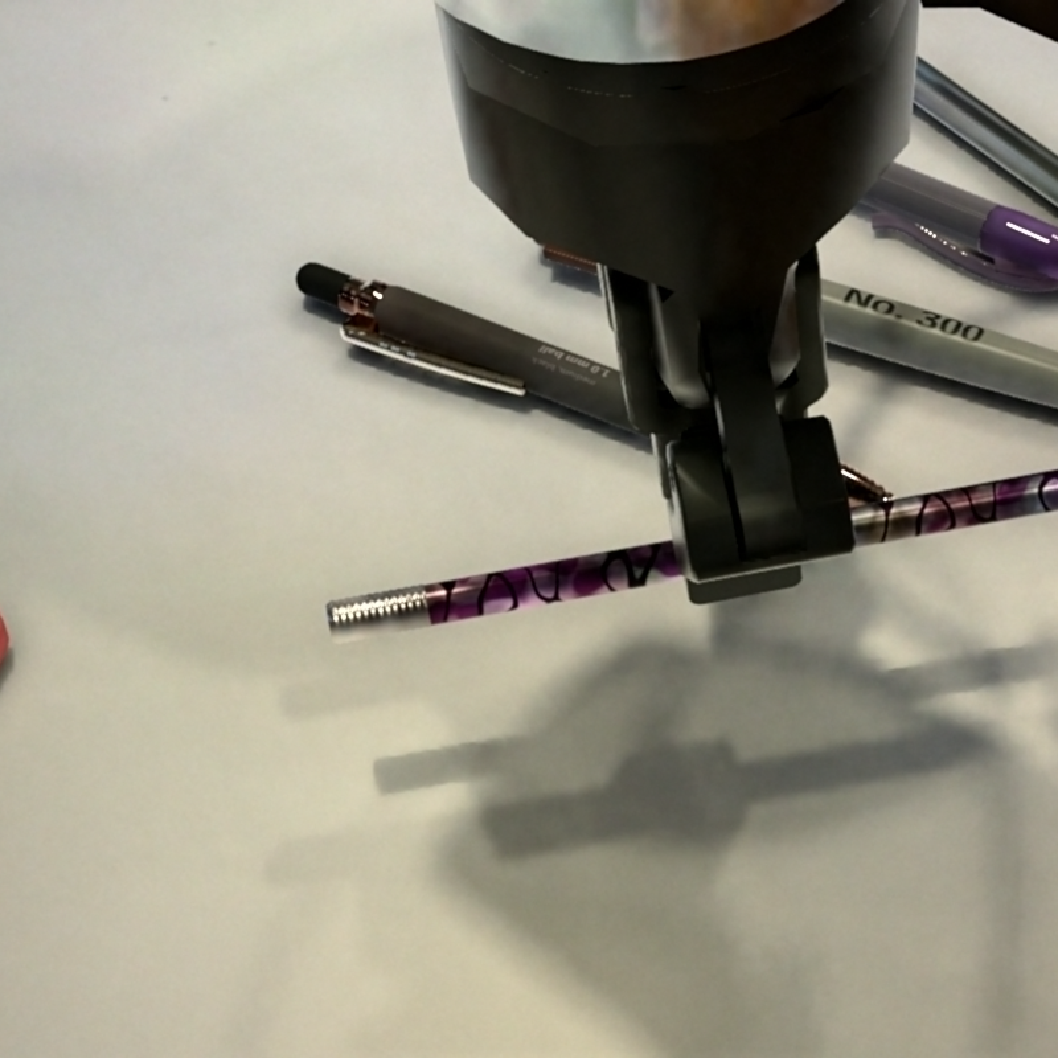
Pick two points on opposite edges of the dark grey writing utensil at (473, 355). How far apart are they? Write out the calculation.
Physical size: about 1.4 cm
Edge pixels: (466, 379), (486, 318)
Apparent size = sqrt((486 - 466)^2 + (379 - 318)^2) = 64 px
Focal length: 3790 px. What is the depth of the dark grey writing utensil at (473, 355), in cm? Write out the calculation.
Depth = focal length * physical size / apparent size = 3790 * 1.4 / 64 = 82.9 cm
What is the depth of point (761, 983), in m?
0.698
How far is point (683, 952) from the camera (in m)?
0.703
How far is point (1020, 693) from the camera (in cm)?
73.4
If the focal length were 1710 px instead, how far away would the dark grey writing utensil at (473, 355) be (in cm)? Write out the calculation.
Depth = focal length * physical size / apparent size = 1710 * 1.4 / 64 = 37.4 cm
